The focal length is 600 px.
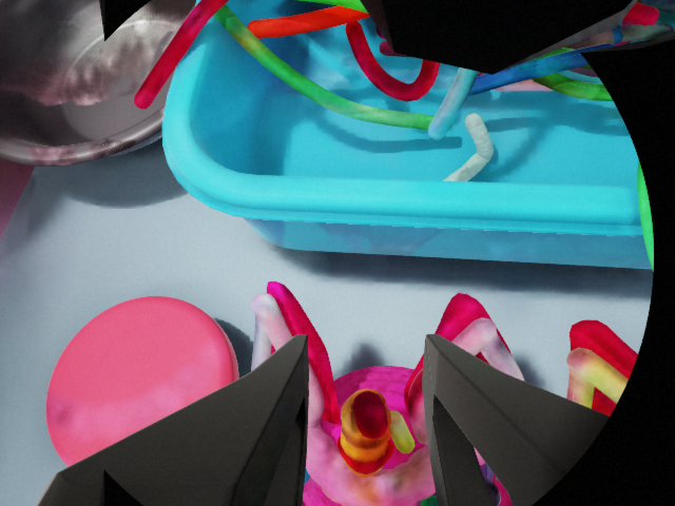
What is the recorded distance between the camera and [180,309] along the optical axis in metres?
0.227

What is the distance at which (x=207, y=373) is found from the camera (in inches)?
8.45

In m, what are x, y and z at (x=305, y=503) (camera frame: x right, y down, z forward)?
(-0.010, 0.082, 0.196)

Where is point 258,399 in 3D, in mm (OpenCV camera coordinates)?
(-11, 20, 84)

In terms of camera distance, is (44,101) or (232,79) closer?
(232,79)

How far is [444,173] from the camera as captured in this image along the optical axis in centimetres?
25.6

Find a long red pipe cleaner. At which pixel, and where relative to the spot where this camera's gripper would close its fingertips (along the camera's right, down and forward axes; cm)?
(192, 20), offset (-5.9, -10.8, 8.6)

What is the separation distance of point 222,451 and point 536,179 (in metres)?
0.210

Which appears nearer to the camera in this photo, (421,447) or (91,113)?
(421,447)

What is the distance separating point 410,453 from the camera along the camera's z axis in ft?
0.583

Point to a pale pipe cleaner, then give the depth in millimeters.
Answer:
(473,168), 248 millimeters

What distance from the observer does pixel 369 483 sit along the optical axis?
6.73 inches

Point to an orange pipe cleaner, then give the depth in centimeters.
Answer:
[290, 23], 23.5 centimeters

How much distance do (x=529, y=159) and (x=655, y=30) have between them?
7.2 centimetres

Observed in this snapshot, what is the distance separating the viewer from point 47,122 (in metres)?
0.301

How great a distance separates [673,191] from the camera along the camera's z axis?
0.63 inches

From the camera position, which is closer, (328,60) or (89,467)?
(89,467)

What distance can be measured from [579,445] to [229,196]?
15.0 cm

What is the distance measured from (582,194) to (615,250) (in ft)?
0.153

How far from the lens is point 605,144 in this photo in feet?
0.810
